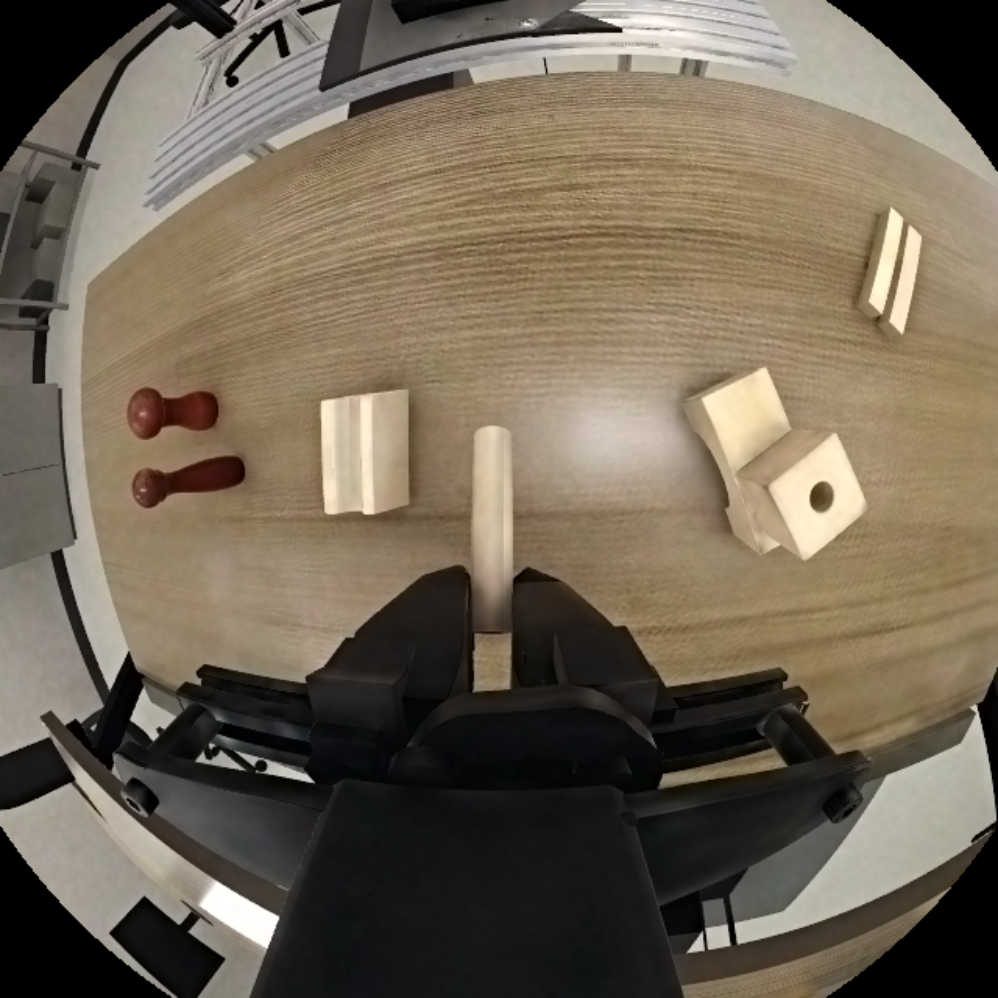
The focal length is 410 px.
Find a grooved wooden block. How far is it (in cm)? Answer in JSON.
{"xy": [367, 442], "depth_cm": 14.8}
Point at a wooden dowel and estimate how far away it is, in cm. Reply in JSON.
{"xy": [484, 574], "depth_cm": 8.4}
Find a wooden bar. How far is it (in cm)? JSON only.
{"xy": [888, 253], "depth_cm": 10.8}
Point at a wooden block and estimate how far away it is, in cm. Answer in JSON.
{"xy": [758, 423], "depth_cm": 12.3}
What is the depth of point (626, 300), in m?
0.152
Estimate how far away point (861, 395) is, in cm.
13.5
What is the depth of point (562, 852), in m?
0.024
